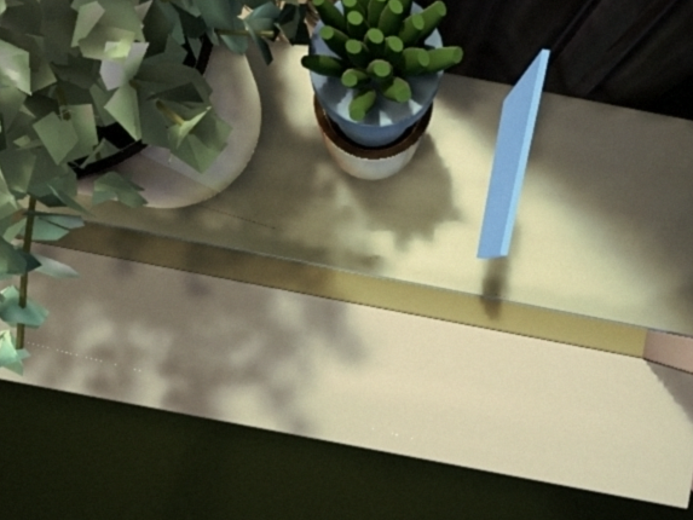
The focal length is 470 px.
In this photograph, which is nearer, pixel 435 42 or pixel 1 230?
pixel 1 230

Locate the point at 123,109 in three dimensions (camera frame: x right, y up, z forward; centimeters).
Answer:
(-4.6, 3.2, 10.1)

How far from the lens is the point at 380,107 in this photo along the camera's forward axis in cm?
14.7

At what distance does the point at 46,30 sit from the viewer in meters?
0.091

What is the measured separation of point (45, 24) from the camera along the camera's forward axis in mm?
90

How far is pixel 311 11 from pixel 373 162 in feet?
1.952

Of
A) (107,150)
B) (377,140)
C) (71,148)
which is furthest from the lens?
(377,140)

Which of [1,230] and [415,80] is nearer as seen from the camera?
[1,230]

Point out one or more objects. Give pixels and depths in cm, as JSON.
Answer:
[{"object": "potted plant", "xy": [26, 55], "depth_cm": 7.9}]

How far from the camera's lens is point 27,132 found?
10.2 cm

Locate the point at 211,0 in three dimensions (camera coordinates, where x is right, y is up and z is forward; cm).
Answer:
(-3.4, 6.7, 12.2)

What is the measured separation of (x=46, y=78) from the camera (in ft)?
0.302

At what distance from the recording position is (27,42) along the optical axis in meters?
0.088

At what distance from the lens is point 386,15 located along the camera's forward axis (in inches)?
5.01

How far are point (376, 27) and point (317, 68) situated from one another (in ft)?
0.072

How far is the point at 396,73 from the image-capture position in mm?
141

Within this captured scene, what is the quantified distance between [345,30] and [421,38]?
2.3 centimetres
